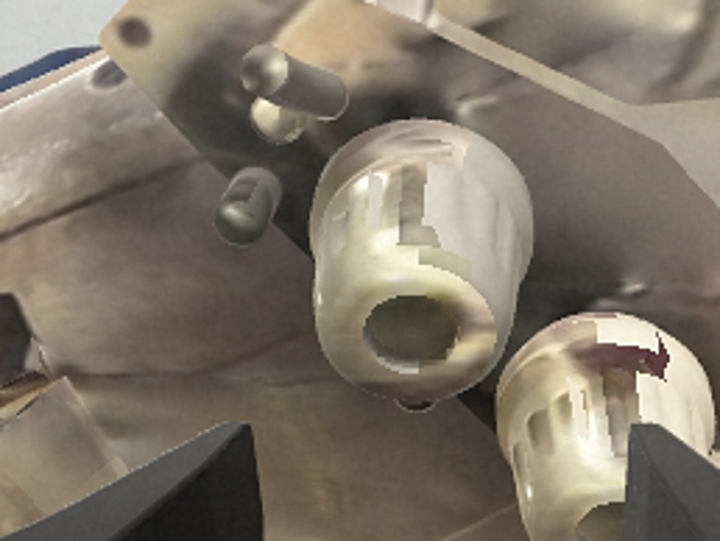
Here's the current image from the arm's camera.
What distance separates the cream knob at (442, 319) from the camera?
5.4 in
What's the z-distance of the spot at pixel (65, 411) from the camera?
8.0 in
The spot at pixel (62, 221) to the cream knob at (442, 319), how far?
3.4 in
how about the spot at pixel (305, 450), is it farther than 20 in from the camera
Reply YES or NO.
NO
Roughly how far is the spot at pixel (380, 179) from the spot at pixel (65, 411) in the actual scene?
3.3 in
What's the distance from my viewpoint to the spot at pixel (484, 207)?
5.7 in
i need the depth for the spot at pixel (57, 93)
8.3 in
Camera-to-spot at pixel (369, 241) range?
5.3 in
